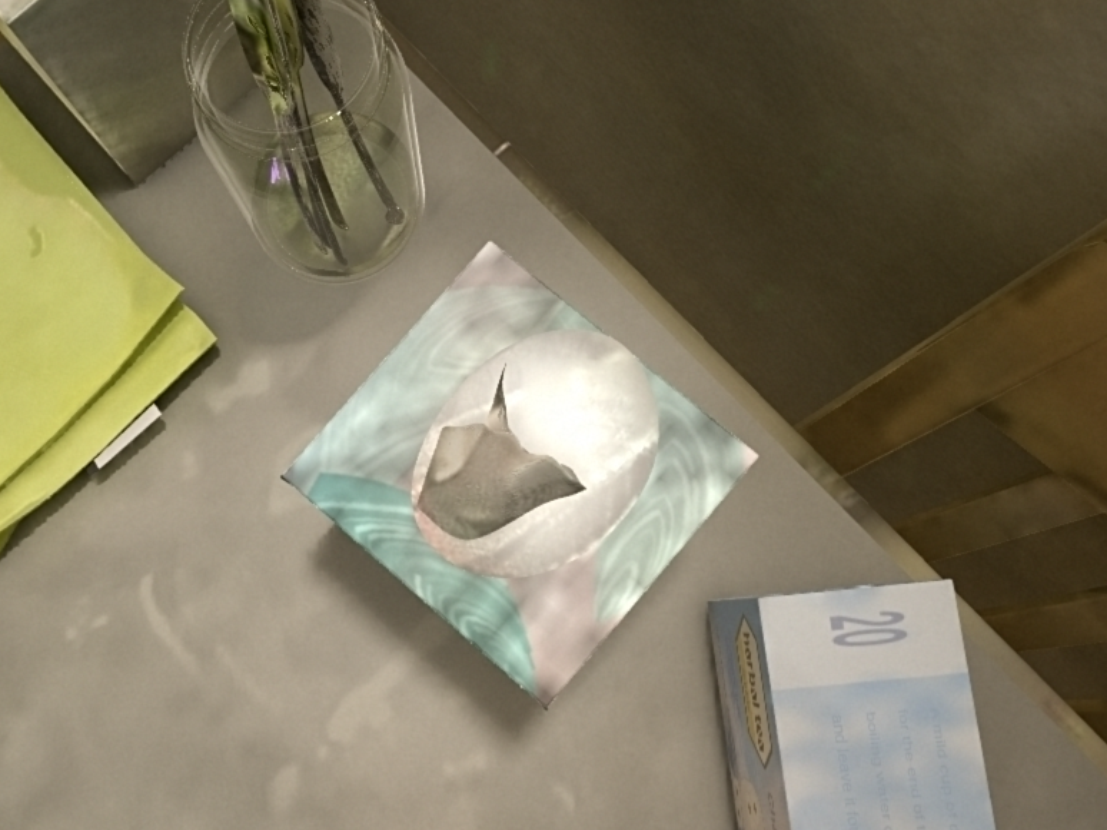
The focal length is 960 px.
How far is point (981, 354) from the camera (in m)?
0.37
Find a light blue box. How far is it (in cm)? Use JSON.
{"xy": [857, 731], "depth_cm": 33.5}
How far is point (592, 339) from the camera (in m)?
0.31
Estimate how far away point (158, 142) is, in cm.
45.2
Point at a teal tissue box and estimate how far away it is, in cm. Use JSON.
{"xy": [509, 513], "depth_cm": 30.4}
